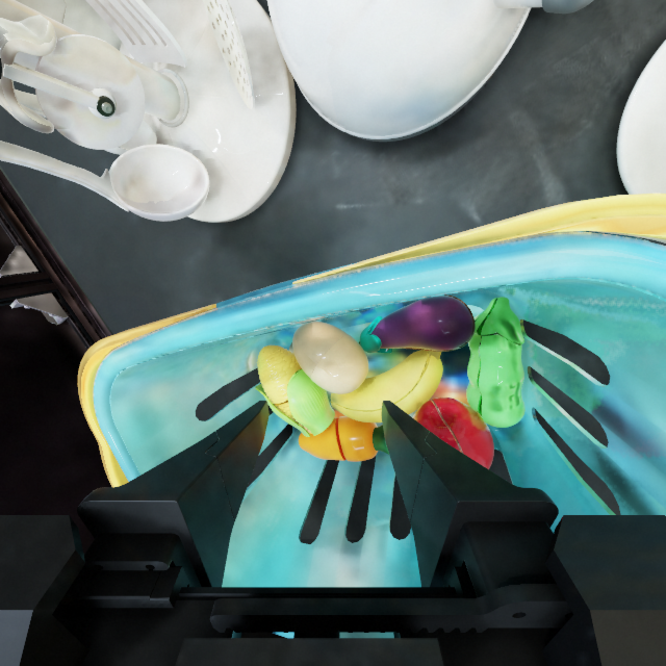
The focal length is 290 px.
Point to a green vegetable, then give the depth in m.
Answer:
(500, 390), 0.164 m

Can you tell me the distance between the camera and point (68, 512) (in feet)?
0.850

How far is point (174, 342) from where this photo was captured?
10.8 centimetres

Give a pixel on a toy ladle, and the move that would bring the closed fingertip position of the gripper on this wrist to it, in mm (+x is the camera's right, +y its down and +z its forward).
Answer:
(160,179), offset (-112, -141, 42)

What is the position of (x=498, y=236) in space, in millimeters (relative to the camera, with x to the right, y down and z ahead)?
(40, -23, 69)

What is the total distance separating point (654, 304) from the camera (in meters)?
0.066

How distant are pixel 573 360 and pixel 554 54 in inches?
6.46

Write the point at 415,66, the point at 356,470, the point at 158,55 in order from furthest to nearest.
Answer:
the point at 356,470 > the point at 158,55 > the point at 415,66

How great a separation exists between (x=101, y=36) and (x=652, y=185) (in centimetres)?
33.3

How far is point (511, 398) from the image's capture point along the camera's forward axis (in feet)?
0.546

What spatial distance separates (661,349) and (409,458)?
0.081 meters

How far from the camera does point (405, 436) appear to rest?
11.3 centimetres

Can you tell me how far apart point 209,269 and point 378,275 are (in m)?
0.212

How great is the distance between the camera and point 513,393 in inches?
6.51

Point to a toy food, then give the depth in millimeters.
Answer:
(349,374), 188 millimeters

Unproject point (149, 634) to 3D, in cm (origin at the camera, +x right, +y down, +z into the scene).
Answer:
(-4.6, 7.5, 7.2)

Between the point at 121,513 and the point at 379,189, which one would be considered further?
the point at 379,189

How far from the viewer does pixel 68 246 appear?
29.5 centimetres

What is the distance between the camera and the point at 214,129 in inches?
7.24

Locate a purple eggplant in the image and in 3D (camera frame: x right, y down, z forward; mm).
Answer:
[388,333], at (36, 0, 184)

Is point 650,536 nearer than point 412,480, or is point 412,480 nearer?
point 650,536

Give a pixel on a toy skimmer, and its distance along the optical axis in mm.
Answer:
(240, 68), 161 mm
